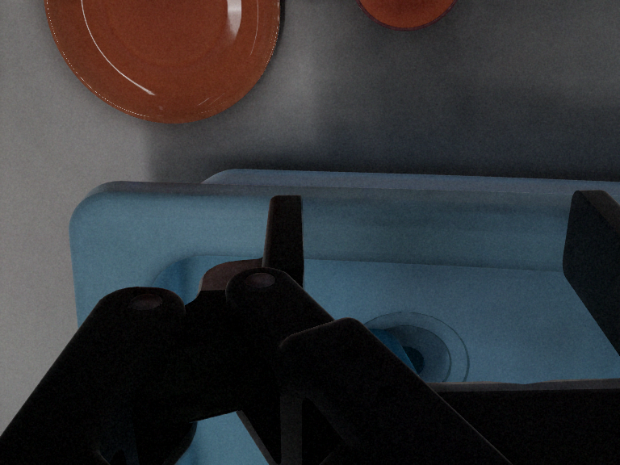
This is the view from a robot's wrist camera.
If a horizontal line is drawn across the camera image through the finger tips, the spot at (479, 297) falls below it.
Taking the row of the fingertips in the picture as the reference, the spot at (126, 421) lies below it.
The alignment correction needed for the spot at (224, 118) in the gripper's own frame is 6.4 cm left and 2.6 cm down.
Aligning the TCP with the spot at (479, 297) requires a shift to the right.
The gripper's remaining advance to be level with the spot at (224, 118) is 16.6 cm.
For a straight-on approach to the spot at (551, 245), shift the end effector 5.2 cm right and 3.7 cm down.
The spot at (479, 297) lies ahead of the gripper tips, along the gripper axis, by 11.5 cm.
